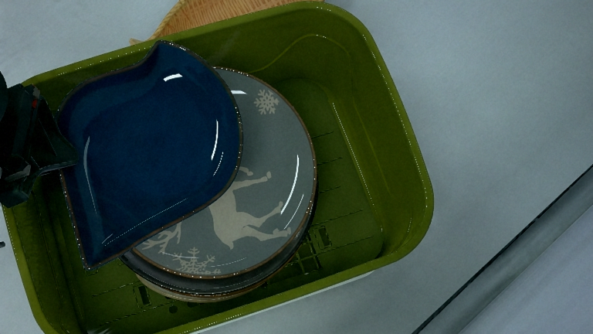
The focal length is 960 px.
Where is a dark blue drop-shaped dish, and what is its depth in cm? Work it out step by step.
Pixel: (137, 182)
Edge pixels: (63, 190), (233, 96)
Size in the image = √((233 − 63)² + (190 − 96)²) = 194 px
Real size ≈ 17.5 cm
Depth = focal length × real size / size in the image = 960 × 17.5 / 194 = 86.6 cm
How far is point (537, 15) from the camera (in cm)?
115.3
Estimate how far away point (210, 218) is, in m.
0.96
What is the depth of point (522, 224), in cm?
107.2
